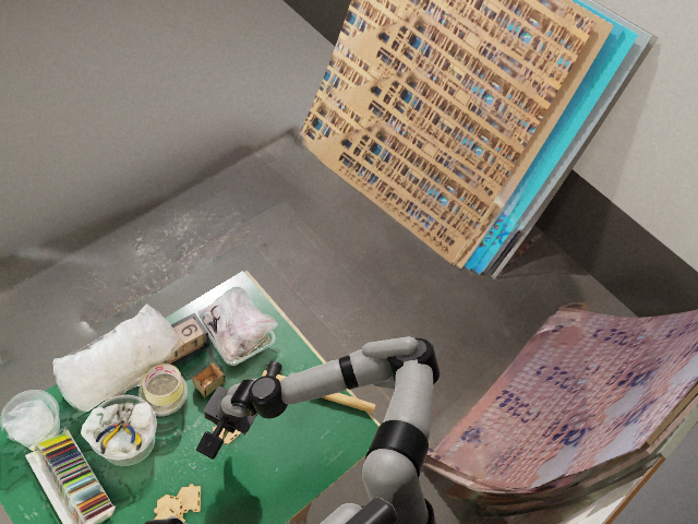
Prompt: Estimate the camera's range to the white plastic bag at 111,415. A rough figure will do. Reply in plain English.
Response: The white plastic bag at 111,415 sits about 1.5m away.

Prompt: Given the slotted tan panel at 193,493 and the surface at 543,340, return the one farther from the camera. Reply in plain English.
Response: The more distant is the surface at 543,340.

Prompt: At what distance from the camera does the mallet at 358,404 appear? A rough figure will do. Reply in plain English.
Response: It's roughly 1.6m from the lens.

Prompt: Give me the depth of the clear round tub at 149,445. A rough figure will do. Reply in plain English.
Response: Roughly 1.5m from the viewpoint.

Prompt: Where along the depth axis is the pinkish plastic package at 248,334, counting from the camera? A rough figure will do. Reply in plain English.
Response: Around 1.6m.

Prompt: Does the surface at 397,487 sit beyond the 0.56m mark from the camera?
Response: yes

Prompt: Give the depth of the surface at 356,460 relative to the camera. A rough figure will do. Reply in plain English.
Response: The surface at 356,460 sits about 1.6m away.

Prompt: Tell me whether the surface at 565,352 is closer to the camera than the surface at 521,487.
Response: no

